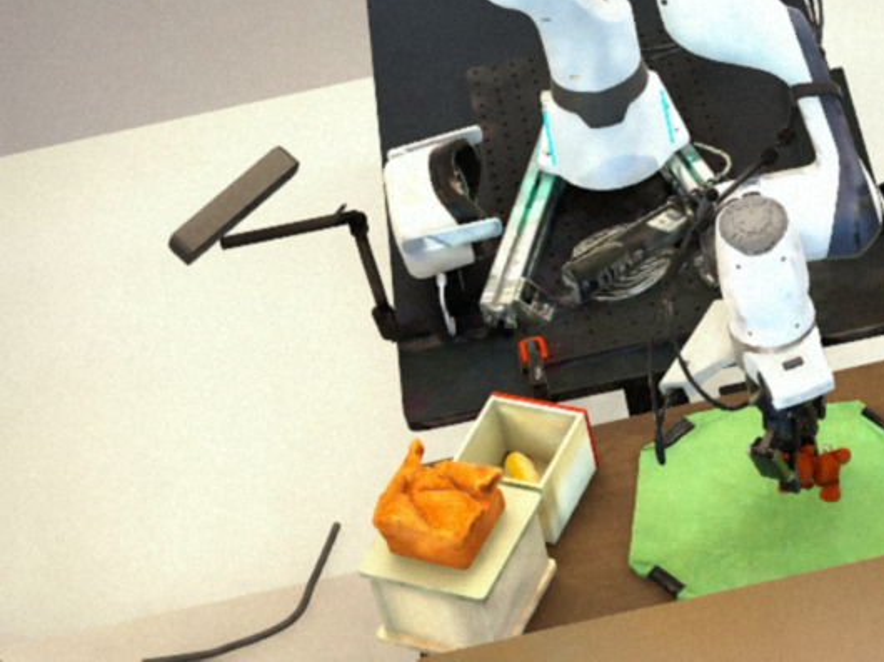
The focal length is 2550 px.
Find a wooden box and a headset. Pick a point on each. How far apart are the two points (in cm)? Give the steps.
Wooden box: pixel (489, 594), depth ~ 255.9 cm
Headset: pixel (419, 209), depth ~ 294.7 cm
Difference across the image ~ 40.5 cm
Depth difference = 294.7 - 255.9 = 38.8 cm
Distance = sqrt(difference across the image**2 + depth difference**2) = sqrt(40.5**2 + 38.8**2) = 56.1 cm
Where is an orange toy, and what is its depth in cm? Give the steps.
Position in the image: (449, 522)
Edges: (385, 489), (493, 527)
Size in pixels = sqrt((493 - 385)**2 + (527 - 489)**2) = 114 px
Physical size ~ 11.7 cm
Depth = focal length * physical size / size in pixels = 2550 * 11.7 / 114 = 261.7 cm
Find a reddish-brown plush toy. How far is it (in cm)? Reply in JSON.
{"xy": [829, 477], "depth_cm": 267.3}
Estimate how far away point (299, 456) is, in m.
3.97
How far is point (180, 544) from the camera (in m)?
3.87
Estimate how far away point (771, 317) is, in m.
2.50
